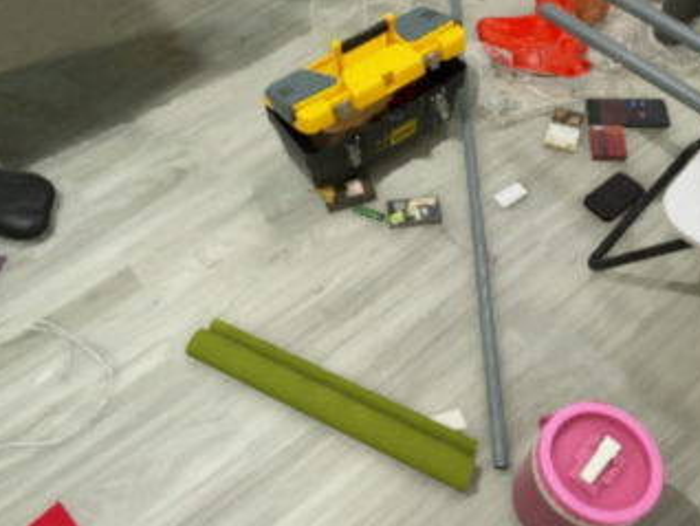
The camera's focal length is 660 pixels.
- Is the long grey pipe at column 489, row 379 more distant from the camera than 210 cm? Format: JSON
- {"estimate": false}
- What depth does the camera see the spot at pixel column 82, row 362 at? Answer in cm. Format: JSON
- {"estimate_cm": 114.3}
- how far away is the black pouch at column 1, row 192 from the camera in this shot
Answer in cm. Format: JSON
- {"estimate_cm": 126.3}
- Compute the norm of the vector from the black pouch at column 1, row 192 to the spot at pixel column 137, row 238. Answer in cm. Format: JSON
- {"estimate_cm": 29.6}
- How far does the camera sit from the spot at pixel column 423, row 318? Answer in cm. Format: JSON
- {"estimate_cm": 114.7}
- How much distance separates the camera from the spot at pixel column 445, row 355? Answer in cm. Format: JSON
- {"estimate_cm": 111.3}
